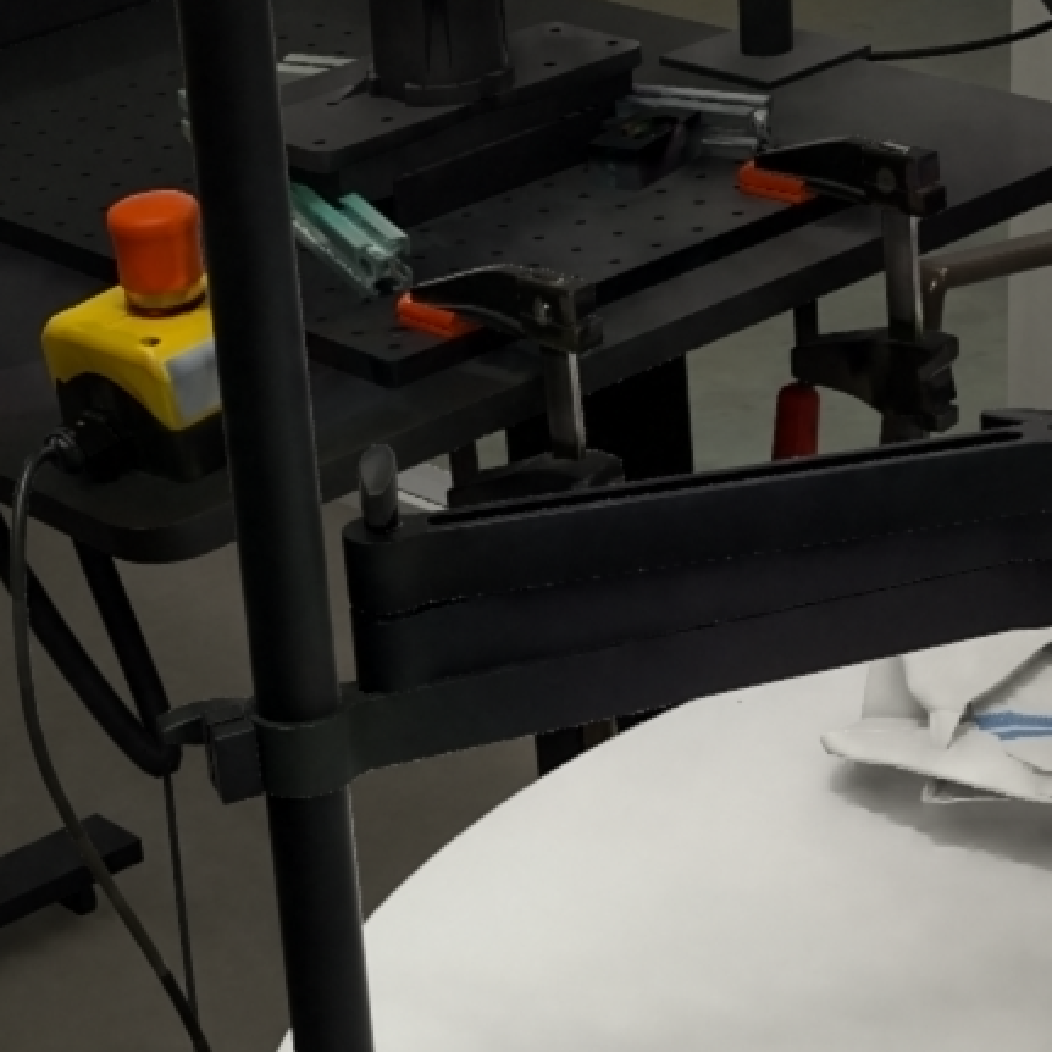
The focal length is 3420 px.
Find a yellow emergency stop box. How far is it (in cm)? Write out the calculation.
Location: (154, 242)
Opposite edges: (149, 192), (165, 292)
Size in the image = √((165 - 149)² + (292 - 192)²) = 101 px
Real size ≈ 4.1 cm
Depth = focal length · real size / size in the image = 3420 · 4.1 / 101 = 138.8 cm
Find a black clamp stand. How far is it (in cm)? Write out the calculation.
Location: (250, 133)
Opposite edges: (214, 350), (304, 340)
Size in the image = √((304 - 214)² + (350 - 340)²) = 91 px
Real size ≈ 2.7 cm
Depth = focal length · real size / size in the image = 3420 · 2.7 / 91 = 101.5 cm
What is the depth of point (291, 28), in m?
1.89
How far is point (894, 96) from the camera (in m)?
1.71
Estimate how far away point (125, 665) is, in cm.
160.7
